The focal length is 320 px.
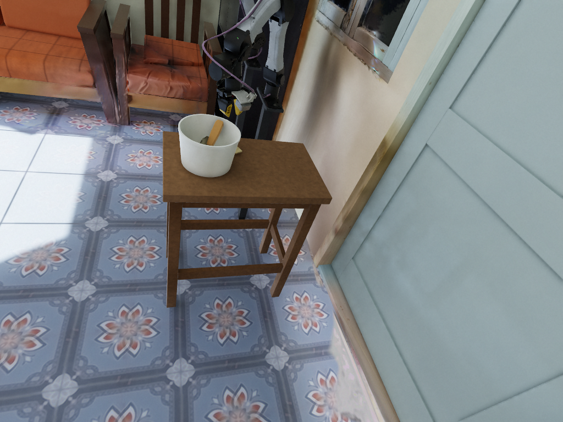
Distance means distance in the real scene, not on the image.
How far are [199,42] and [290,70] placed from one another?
3.505ft

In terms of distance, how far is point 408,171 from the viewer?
4.143 feet

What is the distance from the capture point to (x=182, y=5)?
244.4 centimetres

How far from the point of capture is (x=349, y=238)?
1.647 metres

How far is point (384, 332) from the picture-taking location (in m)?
1.390

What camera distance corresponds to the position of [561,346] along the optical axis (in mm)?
785

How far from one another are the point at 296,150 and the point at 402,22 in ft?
2.160

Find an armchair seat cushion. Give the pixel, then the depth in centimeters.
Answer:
(158, 78), 219.7 centimeters

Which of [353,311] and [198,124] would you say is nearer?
[198,124]

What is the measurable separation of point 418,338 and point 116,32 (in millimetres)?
2324

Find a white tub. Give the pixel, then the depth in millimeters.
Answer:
(221, 154), 1001 millimeters

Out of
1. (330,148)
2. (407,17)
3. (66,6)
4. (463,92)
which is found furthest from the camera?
(66,6)

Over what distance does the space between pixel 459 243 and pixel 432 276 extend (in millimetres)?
174

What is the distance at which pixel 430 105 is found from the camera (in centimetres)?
115.8

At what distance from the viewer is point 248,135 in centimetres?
246.6

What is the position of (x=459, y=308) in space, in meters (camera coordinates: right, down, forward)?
(0.593, 0.324, 1.052)

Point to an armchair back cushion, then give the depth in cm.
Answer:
[169,50], 243.2 cm

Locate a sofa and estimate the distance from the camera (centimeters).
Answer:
(95, 35), 191.7 centimeters

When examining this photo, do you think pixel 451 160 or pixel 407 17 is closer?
pixel 451 160

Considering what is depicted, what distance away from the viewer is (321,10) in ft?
6.220

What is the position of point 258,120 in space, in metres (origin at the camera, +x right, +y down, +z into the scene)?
(-0.177, -0.685, 2.395)

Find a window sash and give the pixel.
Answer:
(390, 19)
